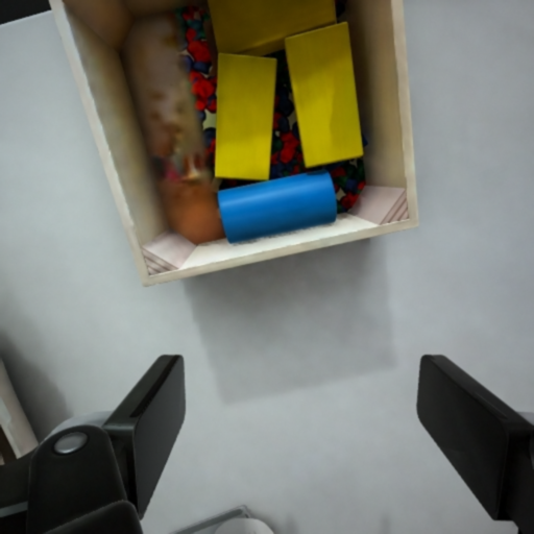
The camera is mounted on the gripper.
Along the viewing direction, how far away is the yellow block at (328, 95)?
6.2 in
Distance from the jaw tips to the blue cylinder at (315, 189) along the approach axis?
2.6 in
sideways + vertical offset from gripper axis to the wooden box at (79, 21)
Left by 3.4 in and up by 5.1 in
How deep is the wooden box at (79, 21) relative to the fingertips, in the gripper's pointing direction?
1.7 in
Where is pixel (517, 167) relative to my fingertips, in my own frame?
Right by 5.9 in, up by 3.3 in and forward by 4.4 in
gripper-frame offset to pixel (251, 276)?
Left by 0.8 in, up by 0.5 in and forward by 4.3 in
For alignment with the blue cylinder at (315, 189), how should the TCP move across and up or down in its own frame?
Right by 0.6 in and up by 2.6 in
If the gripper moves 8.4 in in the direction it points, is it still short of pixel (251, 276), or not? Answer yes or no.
No
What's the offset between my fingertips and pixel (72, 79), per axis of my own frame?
Left by 4.7 in, up by 5.0 in and forward by 3.6 in
